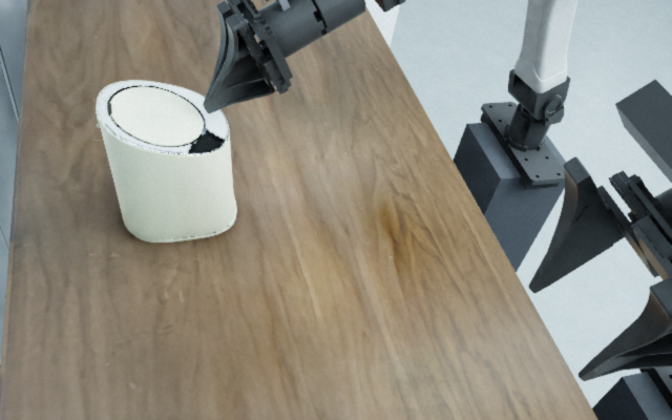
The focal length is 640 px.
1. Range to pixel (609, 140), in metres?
Approximately 2.328 m.
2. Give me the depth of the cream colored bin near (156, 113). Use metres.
Approximately 0.707 m.
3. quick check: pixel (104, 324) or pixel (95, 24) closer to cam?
Pixel (104, 324).
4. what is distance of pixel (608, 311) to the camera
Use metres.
Approximately 1.775 m.
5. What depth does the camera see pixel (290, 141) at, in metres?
Approximately 0.923 m.
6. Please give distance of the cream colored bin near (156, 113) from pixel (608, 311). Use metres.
Approximately 1.482 m.
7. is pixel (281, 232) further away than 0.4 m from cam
Yes.
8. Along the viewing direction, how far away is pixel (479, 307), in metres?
Approximately 0.768 m.
